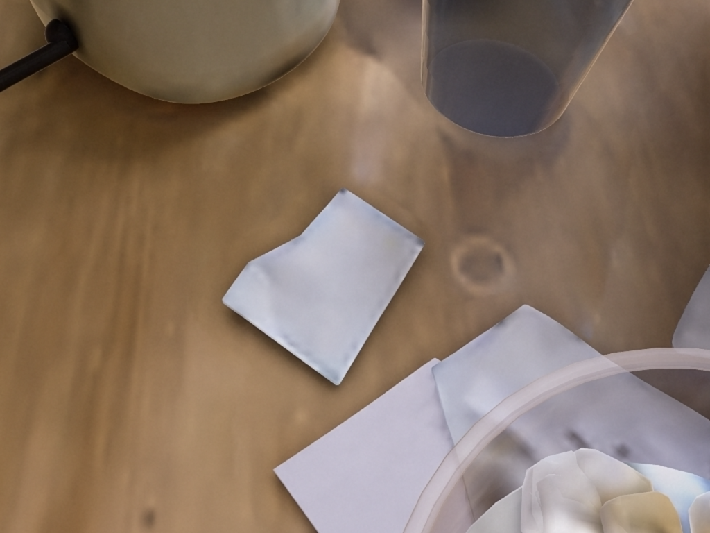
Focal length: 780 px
1. Okay, the white paper located at <345, 243> versus point <564, 458>: which one's closer to the camera?
point <564, 458>
2. If you measured straight from point <186, 34> to point <558, 359> with a ruler, what would you get (inches)?
6.5
3. Is point <493, 511> nearer to the camera than point <356, 217>, or the other way round?
point <493, 511>
4. If I'm looking through this camera, how far away is point <186, 34> (inches)?
10.5
5. Quick one: point <558, 359> nearer the lens than point <299, 20>?
yep
6. Need depth of point <55, 13> from the camera. Answer in inches.
10.9
